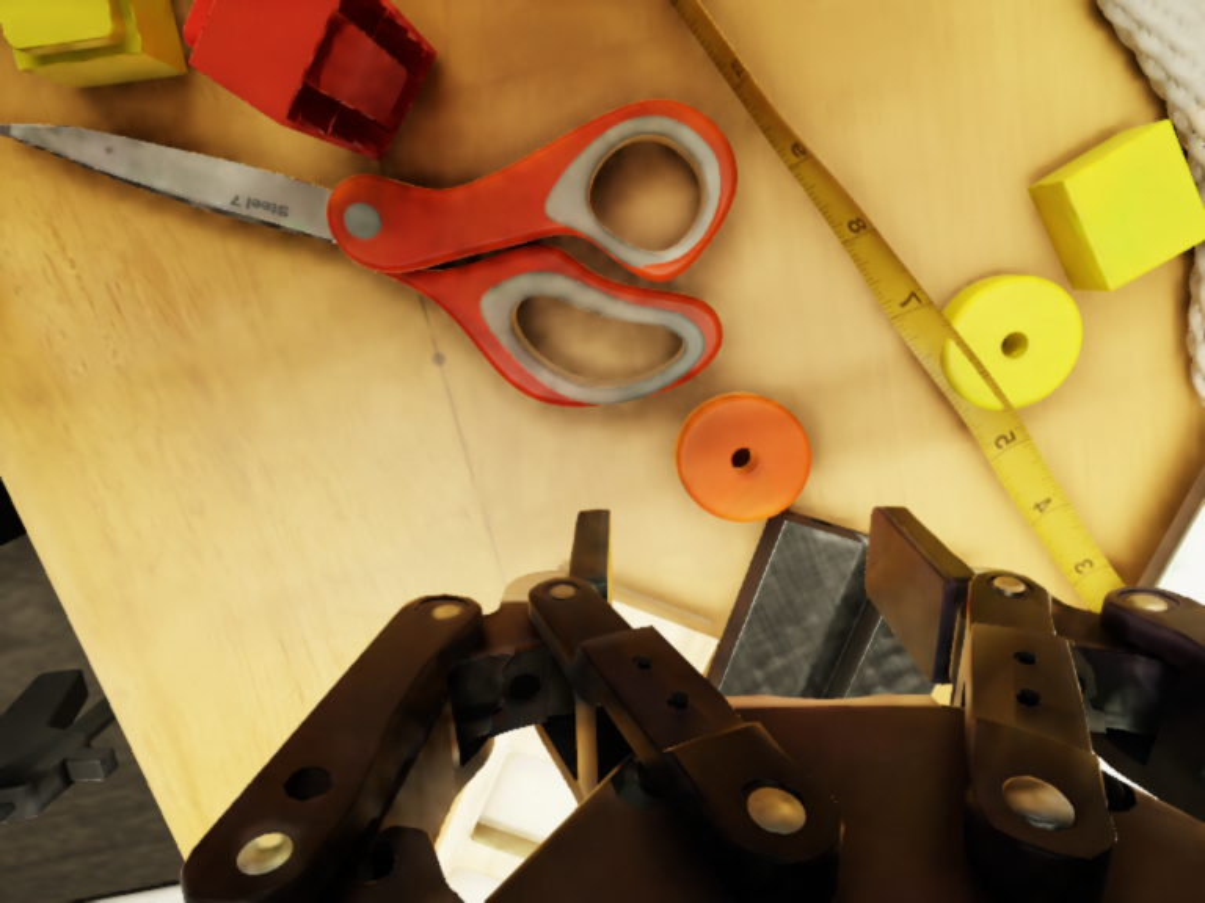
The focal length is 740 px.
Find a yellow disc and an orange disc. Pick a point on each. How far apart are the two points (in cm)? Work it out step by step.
Yellow disc: pixel (1028, 377), depth ~ 20.2 cm
Orange disc: pixel (700, 466), depth ~ 21.1 cm
Offset across the image ~ 9.2 cm
Depth offset = 21.1 - 20.2 = 0.9 cm
Total distance = sqrt(offset across the image**2 + depth offset**2) = sqrt(9.2**2 + 0.9**2) = 9.2 cm
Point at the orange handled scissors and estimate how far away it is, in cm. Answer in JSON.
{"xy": [484, 304], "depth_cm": 19.8}
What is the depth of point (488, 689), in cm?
11.5
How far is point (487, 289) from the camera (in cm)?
19.9
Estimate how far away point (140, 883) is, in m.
1.372
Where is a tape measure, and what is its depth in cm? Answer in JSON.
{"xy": [876, 268], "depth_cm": 19.9}
